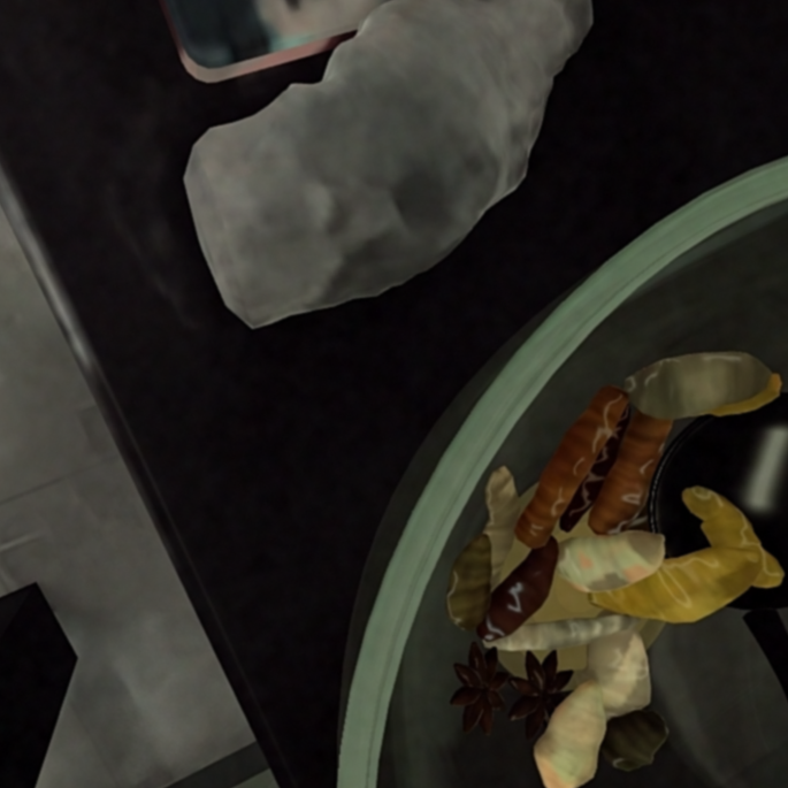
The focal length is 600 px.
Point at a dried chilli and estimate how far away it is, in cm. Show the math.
Pixel: (507, 601)
Endpoints: (480, 637), (559, 554)
Size in the image = √((559 − 480)² + (637 − 554)²) = 115 px
Actual size ≈ 3.3 cm
Depth = focal length × actual size ÷ size in the image = 600 × 3.3 ÷ 115 = 17.2 cm
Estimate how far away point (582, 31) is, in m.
0.14
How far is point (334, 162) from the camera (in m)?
0.13
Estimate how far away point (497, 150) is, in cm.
13.4
